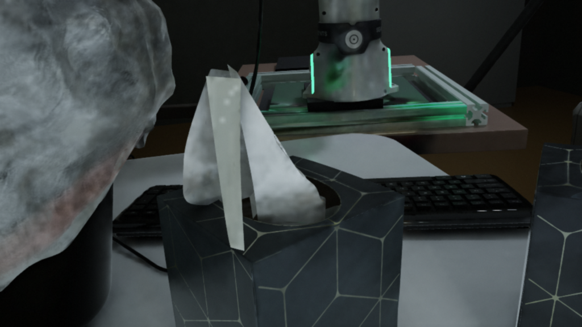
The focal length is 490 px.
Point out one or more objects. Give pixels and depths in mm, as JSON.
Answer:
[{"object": "black keyboard cable", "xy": [165, 269], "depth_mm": 470}, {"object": "tissue", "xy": [233, 152], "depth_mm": 226}]

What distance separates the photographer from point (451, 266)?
454 millimetres

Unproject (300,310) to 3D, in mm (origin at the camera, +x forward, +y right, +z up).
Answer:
(262, 5, -79)

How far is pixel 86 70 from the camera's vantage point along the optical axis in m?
0.303

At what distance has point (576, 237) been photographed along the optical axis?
0.920 feet

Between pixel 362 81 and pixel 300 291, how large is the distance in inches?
26.83

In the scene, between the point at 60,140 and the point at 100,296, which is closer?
the point at 60,140

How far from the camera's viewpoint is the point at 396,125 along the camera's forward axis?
901 mm

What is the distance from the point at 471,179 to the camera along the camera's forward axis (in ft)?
1.956

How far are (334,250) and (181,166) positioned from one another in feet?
1.750

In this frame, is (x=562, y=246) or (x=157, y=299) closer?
(x=562, y=246)

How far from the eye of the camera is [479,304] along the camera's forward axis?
40.0 centimetres

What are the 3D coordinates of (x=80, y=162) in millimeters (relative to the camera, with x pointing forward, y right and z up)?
(330, -142, 1)

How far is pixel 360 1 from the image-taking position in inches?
33.51

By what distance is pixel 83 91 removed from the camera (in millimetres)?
306

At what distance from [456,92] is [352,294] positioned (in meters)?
0.782

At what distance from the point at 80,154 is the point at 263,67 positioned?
135.1cm

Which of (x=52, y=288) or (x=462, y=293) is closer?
(x=52, y=288)
